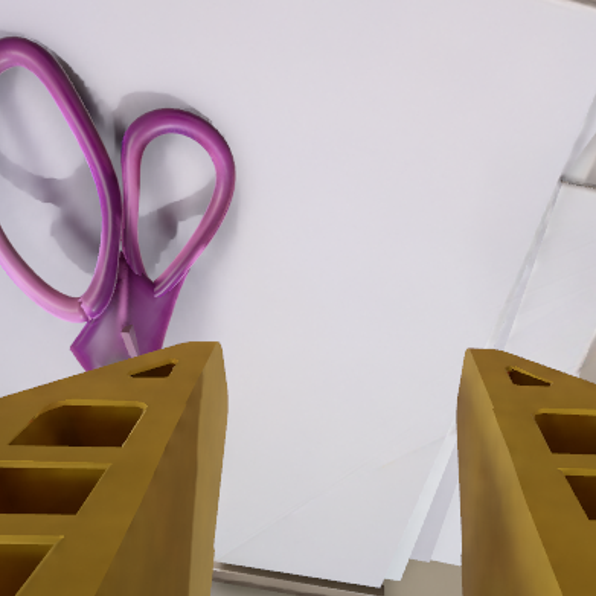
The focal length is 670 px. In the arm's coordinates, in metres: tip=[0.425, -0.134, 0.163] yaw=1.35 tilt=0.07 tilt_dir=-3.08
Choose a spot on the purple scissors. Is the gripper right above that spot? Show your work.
Purple scissors: at (112, 331)
Going straight down, the gripper lands at: (363, 78)
Offset right in the picture: about -0.082 m
Offset up in the picture: about -0.078 m
Picture right, in the arm's axes = (cos(yaw), sin(yaw)) = (cos(1.35), sin(1.35)) = (0.219, 0.976)
Picture up, in the arm's axes = (-sin(yaw), cos(yaw)) = (-0.976, 0.219)
Move = offset right * picture right + offset up * picture up = -0.082 * (0.219, 0.976) + (-0.078) * (-0.976, 0.219) = (0.058, -0.097) m
Goal = tip + move = (0.425, -0.134) + (0.058, -0.097) = (0.483, -0.231) m
Distance to move = sqrt(0.058^2 + (-0.097)^2) = 0.113 m
Lined up (within 0.02 m)? 0.113 >= 0.02, so no
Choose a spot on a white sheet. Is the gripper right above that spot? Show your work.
White sheet: at (579, 301)
Going straight down, the gripper lands at: (363, 78)
Offset right in the picture: about 0.086 m
Offset up in the picture: about -0.083 m
Picture right, in the arm's axes = (cos(yaw), sin(yaw)) = (cos(1.35), sin(1.35)) = (0.219, 0.976)
Picture up, in the arm's axes = (-sin(yaw), cos(yaw)) = (-0.976, 0.219)
Move = offset right * picture right + offset up * picture up = 0.086 * (0.219, 0.976) + (-0.083) * (-0.976, 0.219) = (0.100, 0.066) m
Goal = tip + move = (0.425, -0.134) + (0.100, 0.066) = (0.525, -0.068) m
Distance to move = sqrt(0.100^2 + 0.066^2) = 0.120 m
Lined up (within 0.02 m)? 0.120 >= 0.02, so no
